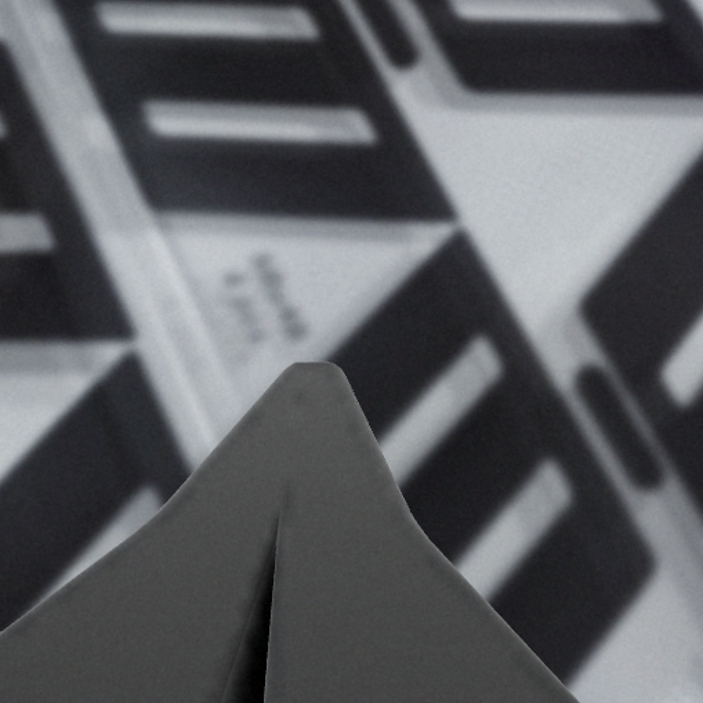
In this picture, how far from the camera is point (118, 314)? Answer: 0.183 meters.
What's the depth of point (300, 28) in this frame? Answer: 0.202 meters.
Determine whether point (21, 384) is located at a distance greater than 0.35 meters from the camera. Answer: No.
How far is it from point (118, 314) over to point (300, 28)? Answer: 0.068 meters.
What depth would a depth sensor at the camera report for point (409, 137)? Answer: 0.196 meters.
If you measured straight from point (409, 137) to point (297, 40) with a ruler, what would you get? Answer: 0.030 meters.
